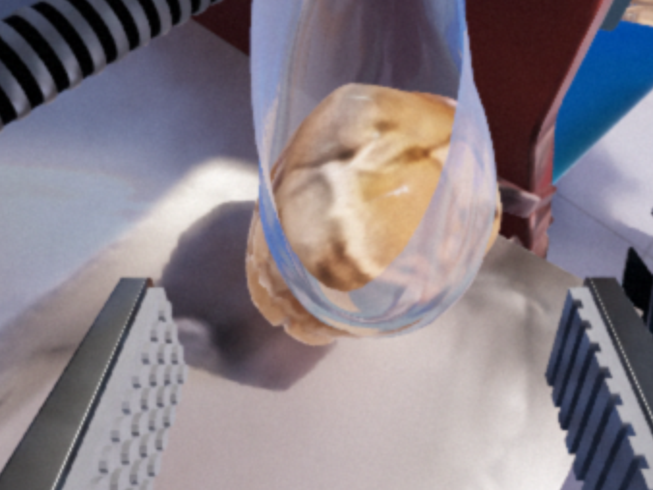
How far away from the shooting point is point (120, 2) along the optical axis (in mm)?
262

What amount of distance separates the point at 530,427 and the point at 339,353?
0.110 meters

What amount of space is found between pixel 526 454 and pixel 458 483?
40mm

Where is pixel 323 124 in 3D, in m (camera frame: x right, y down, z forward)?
(-0.001, -0.053, 0.250)

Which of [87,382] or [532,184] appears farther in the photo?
[532,184]

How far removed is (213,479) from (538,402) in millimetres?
174

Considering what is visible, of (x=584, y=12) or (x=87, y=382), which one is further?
(x=584, y=12)

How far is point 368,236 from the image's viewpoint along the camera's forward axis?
0.232 m

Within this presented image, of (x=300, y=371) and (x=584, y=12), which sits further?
(x=300, y=371)

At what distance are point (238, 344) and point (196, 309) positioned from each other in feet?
0.105

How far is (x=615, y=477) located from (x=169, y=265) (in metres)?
0.304

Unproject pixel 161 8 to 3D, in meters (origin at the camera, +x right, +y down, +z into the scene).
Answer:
(-0.079, -0.114, 0.274)

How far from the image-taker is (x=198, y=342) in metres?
0.329

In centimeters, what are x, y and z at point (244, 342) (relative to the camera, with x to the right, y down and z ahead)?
(-4.4, 5.2, 33.0)

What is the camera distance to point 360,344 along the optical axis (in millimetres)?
334

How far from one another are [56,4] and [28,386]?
18.7cm

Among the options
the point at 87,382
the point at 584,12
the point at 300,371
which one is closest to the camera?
the point at 87,382

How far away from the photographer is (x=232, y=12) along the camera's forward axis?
0.419m

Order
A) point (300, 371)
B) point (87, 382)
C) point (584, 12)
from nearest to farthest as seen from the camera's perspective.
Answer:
point (87, 382) < point (584, 12) < point (300, 371)

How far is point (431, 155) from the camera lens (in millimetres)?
245

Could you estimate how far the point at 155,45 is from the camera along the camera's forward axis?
0.442m

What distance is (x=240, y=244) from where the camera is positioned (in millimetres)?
361

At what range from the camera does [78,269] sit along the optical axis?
345 mm
